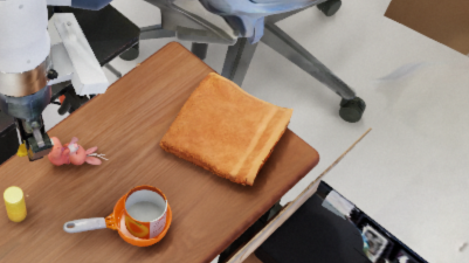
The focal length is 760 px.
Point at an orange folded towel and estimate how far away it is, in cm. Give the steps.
Location: (213, 116)
Opposite edges: (181, 107), (272, 149)
Span in pixels = sqrt((272 - 181)**2 + (149 - 107)**2) = 100 px
True span ~ 16.9 cm
Distance from the camera = focal length * true span / span in pixels = 760 * 16.9 / 100 = 128.4 cm
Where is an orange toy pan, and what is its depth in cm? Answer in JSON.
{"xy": [83, 223], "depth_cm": 113.8}
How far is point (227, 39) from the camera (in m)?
1.82
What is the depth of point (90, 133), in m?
1.27
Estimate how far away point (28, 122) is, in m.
1.01
